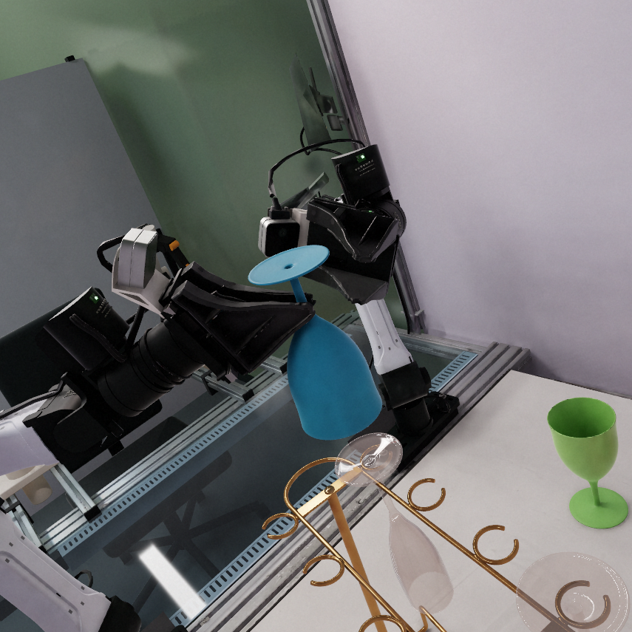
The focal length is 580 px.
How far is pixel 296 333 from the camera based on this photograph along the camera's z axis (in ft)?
1.768

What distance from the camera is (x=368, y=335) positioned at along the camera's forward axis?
1.037 m

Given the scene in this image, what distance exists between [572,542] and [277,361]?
0.849 metres

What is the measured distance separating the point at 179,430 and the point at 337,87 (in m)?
1.361

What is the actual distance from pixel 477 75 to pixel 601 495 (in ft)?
2.284

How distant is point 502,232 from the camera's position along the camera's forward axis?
1126mm

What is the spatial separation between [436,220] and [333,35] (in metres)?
0.435

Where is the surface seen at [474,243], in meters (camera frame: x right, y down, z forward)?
(0.324, -0.149, 1.193)

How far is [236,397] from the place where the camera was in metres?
1.455

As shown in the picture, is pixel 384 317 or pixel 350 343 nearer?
pixel 350 343

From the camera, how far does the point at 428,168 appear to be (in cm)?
117.5

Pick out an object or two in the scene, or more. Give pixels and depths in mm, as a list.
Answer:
- clear wine glass [591,592]: 401 mm
- blue wine glass [332,355]: 525 mm
- gold wine glass rack [358,566]: 608 mm
- green wine glass [592,430]: 831 mm

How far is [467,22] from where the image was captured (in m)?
0.948

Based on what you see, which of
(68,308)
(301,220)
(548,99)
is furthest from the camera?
(548,99)

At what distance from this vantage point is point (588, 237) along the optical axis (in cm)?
99.8

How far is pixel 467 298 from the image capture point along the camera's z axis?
129.2cm

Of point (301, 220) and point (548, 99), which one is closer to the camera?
point (301, 220)

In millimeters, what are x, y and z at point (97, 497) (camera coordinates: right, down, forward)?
(-482, 401, 1290)
